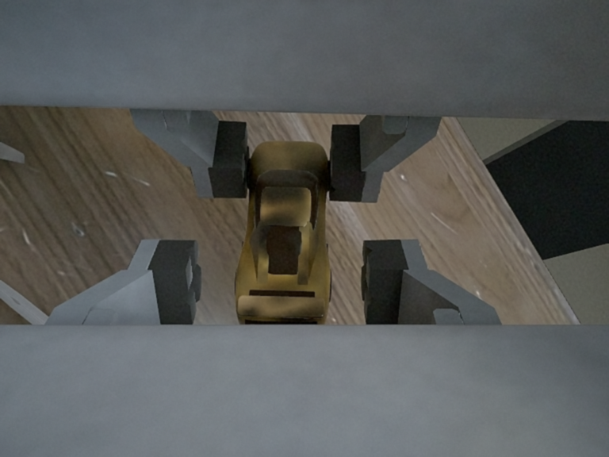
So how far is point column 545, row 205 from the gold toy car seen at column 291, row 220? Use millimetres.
~605 millimetres
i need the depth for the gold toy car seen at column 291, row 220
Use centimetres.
~15.3 centimetres
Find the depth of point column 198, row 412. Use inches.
~3.6 inches
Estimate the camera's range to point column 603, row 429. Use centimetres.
~8.8 centimetres
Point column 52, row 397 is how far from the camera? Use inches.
~3.7 inches
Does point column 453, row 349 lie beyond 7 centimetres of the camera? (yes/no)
Yes
